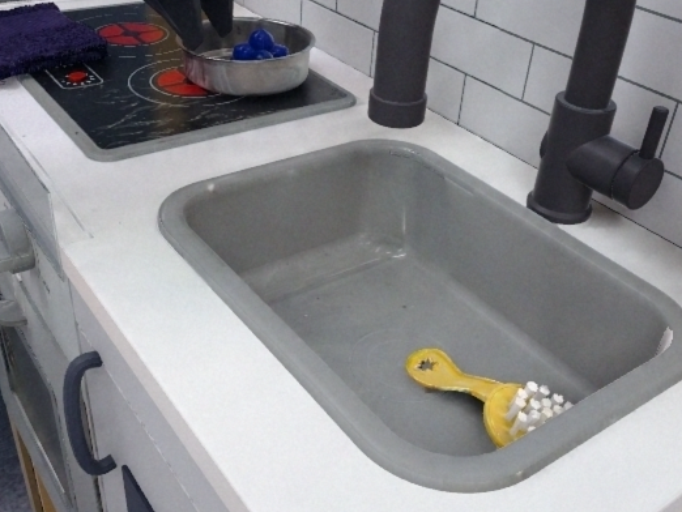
Looking at this photo, what's the depth of the purple cloth at x=47, y=33?
56.1 cm
How far does the camera sit from the black tap at x=639, y=174?
37.2 cm
What's the distance to the yellow brush at x=519, y=406 from the camera position?
35.3 cm
